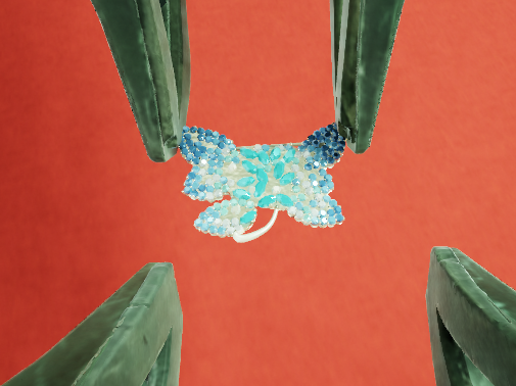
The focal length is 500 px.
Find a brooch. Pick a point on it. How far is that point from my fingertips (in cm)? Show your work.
Where the fingertips would meet: pixel (300, 283), depth ≈ 9.8 cm
Brooch: pixel (294, 190), depth ≈ 11.3 cm
Forward = object depth − fingertip depth = 11.3 − 9.8 = 1.5 cm
Right of the fingertips ≈ -0.1 cm
Down from the fingertips ≈ -1.7 cm
Distance = √(forward² + right² + down²) = √(1.5² + (-0.1)² + (-1.7)²) = 2.3 cm
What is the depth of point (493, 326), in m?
0.066
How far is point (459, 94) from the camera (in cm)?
29.1
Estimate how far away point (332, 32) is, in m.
0.124
